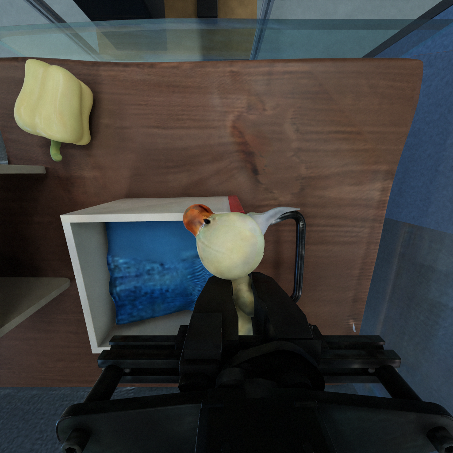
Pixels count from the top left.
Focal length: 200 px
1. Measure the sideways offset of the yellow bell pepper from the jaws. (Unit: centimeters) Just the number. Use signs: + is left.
+14.6
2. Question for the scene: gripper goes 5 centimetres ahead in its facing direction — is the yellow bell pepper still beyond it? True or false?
true
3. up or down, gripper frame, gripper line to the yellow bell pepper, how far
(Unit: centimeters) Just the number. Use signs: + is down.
-11.4
